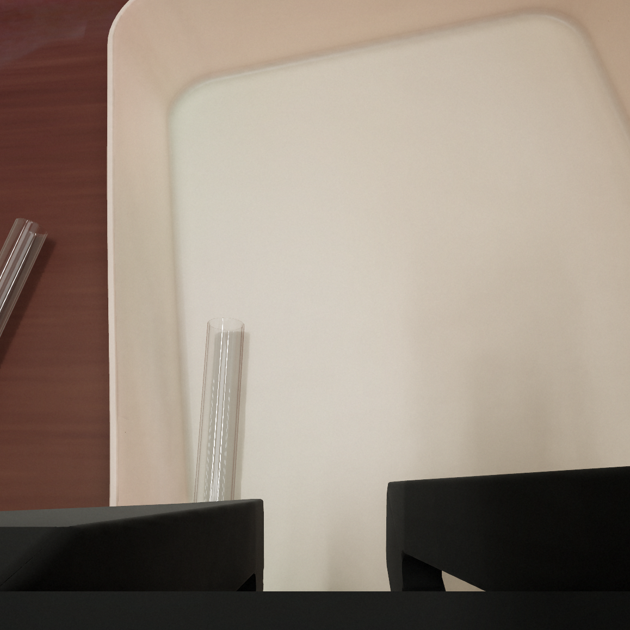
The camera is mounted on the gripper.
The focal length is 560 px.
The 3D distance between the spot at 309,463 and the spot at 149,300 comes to 6.9 centimetres.
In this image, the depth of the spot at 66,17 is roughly 25.8 centimetres.
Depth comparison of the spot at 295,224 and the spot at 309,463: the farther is the spot at 295,224.
